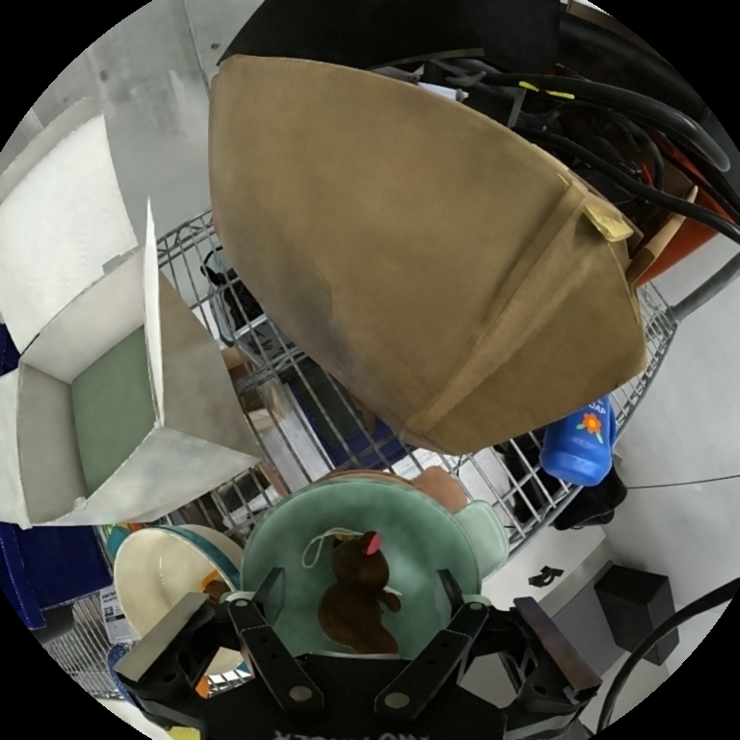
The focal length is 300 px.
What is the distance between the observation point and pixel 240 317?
41.8 centimetres

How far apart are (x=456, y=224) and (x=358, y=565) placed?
0.492 feet

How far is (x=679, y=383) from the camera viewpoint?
0.367 metres

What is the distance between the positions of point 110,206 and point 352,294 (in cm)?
17.7

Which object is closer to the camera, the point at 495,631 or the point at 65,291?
the point at 495,631

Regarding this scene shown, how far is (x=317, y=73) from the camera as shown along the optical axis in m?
0.077

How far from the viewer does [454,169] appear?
63mm

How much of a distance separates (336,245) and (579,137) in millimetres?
190

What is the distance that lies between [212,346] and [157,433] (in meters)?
0.146

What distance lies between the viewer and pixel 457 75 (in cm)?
8.1

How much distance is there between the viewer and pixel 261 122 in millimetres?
124

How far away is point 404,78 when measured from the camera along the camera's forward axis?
133mm

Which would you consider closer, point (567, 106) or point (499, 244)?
point (499, 244)

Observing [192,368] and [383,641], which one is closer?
[383,641]

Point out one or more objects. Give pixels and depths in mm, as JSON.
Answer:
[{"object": "white cardboard box", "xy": [102, 438], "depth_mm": 149}, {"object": "brown plush toy", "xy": [362, 589], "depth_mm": 122}, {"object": "brown cardboard box", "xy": [428, 289], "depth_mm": 95}]

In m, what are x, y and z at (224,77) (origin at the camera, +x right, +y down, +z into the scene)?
(-0.121, -0.242, 0.136)

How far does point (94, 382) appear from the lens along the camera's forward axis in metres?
0.162

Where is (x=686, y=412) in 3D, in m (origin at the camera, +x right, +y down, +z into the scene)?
(0.681, 0.092, 0.367)
